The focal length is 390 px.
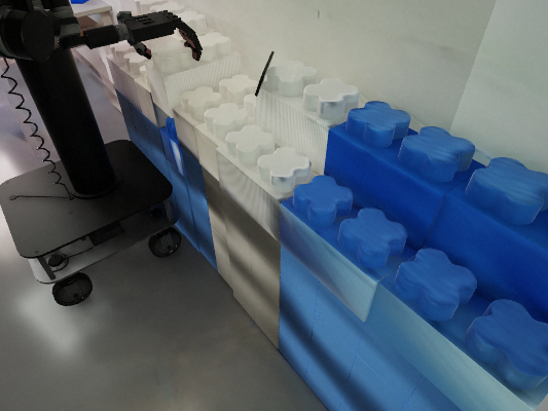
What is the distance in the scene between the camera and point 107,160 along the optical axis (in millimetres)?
1486

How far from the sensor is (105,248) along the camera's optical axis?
58.96 inches

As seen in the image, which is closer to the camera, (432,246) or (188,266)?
(432,246)

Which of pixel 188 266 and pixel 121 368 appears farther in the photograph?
pixel 188 266

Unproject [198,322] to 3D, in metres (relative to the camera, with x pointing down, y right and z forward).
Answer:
(0.472, -0.304, 1.545)

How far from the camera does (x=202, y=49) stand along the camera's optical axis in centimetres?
125.9

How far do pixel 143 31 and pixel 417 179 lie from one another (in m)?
0.87

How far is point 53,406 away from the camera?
1.30 m

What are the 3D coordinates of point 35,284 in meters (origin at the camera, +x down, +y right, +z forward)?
(0.352, -1.066, 1.673)

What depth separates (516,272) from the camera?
27.51 inches

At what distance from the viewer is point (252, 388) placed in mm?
1355

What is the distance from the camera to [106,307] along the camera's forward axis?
5.211 ft

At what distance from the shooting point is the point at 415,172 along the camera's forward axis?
791mm

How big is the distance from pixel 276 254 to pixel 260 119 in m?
0.40

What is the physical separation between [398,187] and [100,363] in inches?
49.48

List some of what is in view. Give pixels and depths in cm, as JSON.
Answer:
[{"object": "blue block", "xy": [455, 353], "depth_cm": 68.7}, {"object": "white block", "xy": [262, 183], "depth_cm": 100.4}]

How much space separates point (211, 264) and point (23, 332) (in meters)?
0.80

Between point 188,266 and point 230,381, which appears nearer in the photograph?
point 230,381
